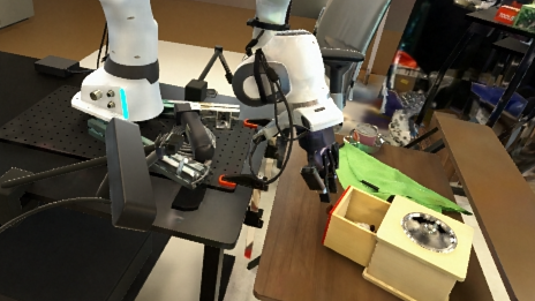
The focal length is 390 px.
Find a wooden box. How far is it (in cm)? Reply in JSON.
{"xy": [409, 271], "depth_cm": 70.7}
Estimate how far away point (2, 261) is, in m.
1.191
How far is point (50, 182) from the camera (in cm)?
83.7
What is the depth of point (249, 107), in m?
1.227
